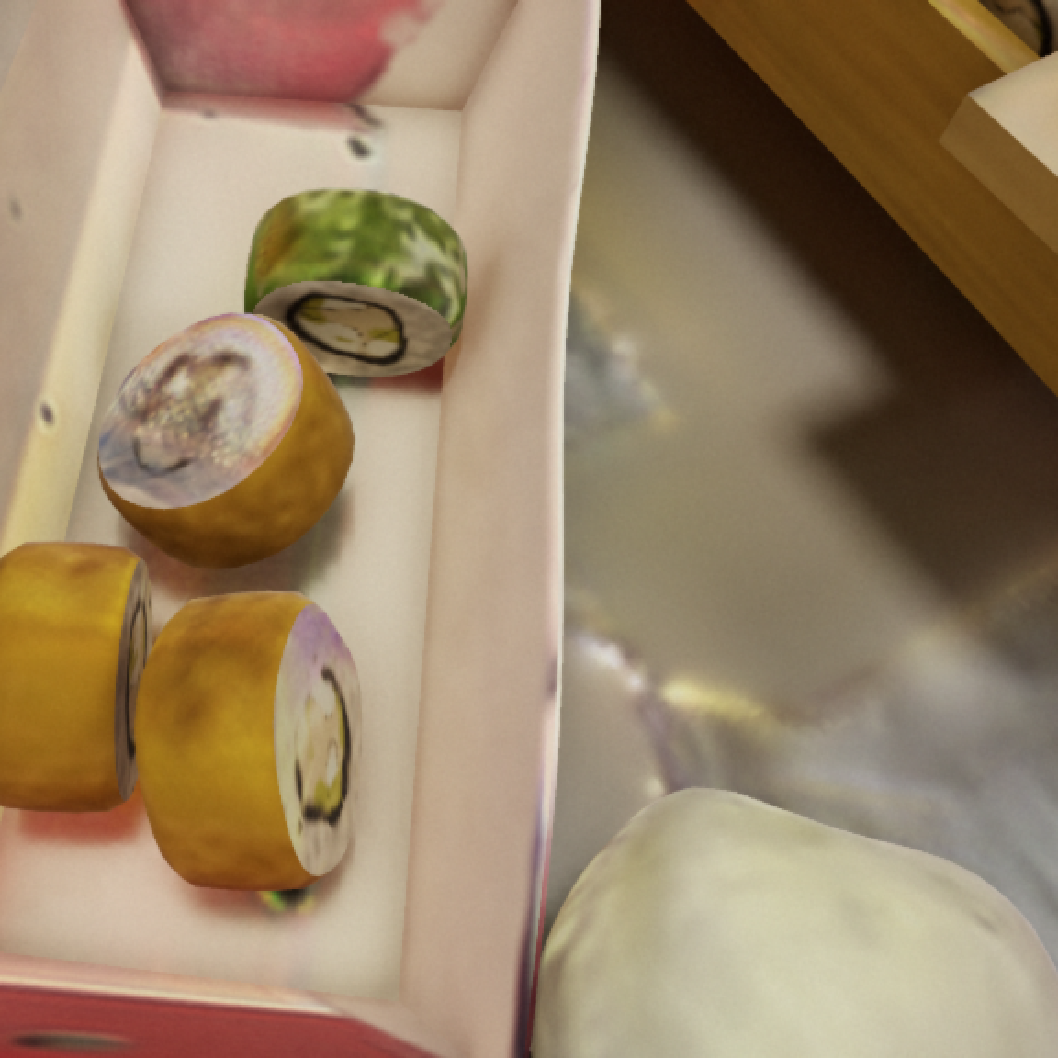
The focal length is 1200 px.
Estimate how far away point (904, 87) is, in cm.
21.9
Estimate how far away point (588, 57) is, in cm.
21.1
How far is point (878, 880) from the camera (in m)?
0.160
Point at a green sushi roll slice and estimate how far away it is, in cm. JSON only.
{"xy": [381, 283], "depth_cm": 22.0}
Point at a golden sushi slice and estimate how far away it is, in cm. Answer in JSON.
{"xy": [272, 788], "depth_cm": 16.6}
